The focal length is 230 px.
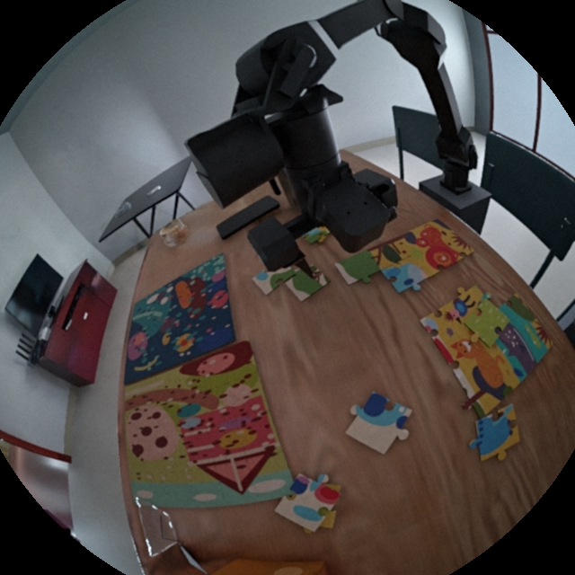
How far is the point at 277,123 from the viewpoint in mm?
148

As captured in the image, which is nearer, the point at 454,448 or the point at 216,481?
the point at 454,448

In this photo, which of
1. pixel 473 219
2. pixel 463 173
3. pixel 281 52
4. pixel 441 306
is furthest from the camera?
pixel 473 219

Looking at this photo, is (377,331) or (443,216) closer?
(377,331)

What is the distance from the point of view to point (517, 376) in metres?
0.16

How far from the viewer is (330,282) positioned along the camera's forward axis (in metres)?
0.35

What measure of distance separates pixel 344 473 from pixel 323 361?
14.4 cm

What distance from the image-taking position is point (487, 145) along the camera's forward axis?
1.300 ft

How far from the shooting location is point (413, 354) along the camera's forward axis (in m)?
0.24

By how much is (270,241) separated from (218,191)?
0.09 metres

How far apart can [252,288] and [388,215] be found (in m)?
0.28

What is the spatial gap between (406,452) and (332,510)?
0.10m

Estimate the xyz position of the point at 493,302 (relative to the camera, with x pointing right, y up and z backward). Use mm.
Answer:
(300, -22, -234)

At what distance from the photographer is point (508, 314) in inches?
8.28

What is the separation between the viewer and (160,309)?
0.45 m

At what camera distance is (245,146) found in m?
0.14

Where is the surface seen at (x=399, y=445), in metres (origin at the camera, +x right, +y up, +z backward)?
(0.122, -0.173, -0.186)
